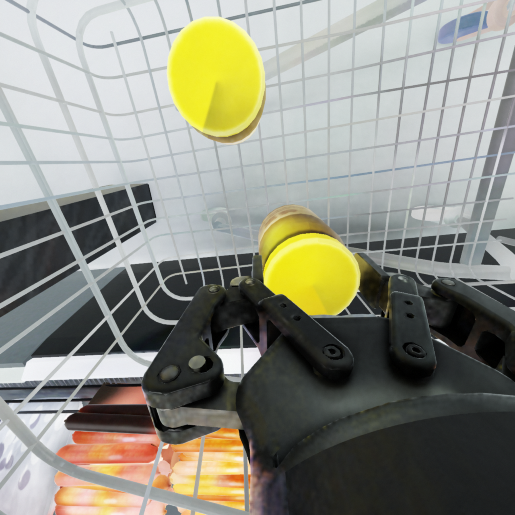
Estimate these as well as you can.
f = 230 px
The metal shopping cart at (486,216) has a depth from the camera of 12.8 inches.
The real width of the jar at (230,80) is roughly 2.5 inches.
